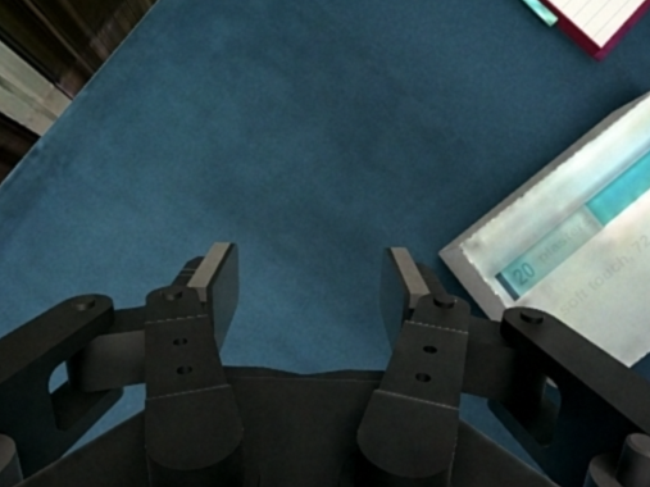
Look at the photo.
Question: So which is further, the point at (312, 230) or the point at (644, 428)?
Answer: The point at (312, 230)

Question: So which is further, the point at (571, 330) or the point at (330, 66)?
Answer: The point at (330, 66)

Question: What distance separates the point at (280, 296) from the camera? A rough figure will do. Say it as you would aloud.
Answer: Twenty-seven centimetres

